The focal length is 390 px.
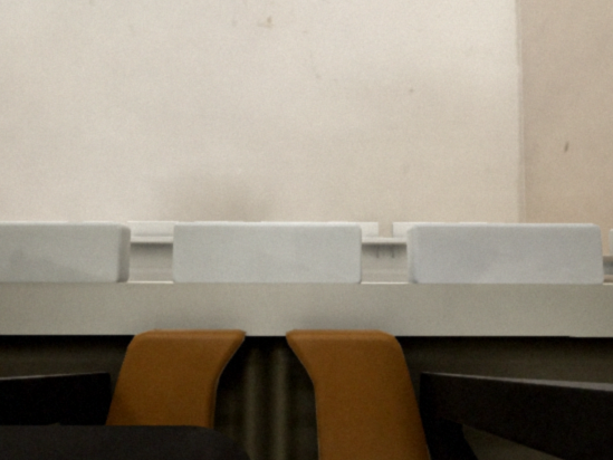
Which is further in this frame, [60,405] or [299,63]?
[299,63]

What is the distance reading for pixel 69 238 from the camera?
11.3 cm

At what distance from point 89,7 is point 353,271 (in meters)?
0.55

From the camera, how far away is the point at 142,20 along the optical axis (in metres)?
0.49

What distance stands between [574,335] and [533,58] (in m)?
0.49

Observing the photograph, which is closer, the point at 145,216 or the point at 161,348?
the point at 161,348

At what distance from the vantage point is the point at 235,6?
497 mm

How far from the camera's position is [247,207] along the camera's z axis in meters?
0.48

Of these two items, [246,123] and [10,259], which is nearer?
[10,259]

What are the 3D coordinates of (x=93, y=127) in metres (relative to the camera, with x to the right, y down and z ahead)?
(-0.263, -0.126, 0.476)

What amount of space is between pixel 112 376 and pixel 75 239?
1.63 inches

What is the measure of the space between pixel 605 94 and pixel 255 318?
0.43 meters

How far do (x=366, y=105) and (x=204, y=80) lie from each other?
0.21 m

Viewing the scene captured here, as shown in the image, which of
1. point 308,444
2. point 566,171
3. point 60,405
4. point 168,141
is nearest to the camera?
point 60,405

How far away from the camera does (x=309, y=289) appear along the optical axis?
0.11 m

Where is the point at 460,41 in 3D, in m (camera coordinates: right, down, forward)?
(0.198, -0.242, 0.514)

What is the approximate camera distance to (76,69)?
0.48m

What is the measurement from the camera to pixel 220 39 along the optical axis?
493mm

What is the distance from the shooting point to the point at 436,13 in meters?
0.52

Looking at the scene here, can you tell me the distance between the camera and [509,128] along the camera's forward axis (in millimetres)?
511

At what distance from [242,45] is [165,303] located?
46.2cm

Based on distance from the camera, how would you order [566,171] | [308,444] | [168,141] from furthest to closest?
1. [168,141]
2. [566,171]
3. [308,444]

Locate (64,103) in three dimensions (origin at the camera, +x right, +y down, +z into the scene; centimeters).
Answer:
(-29.9, -15.6, 47.5)
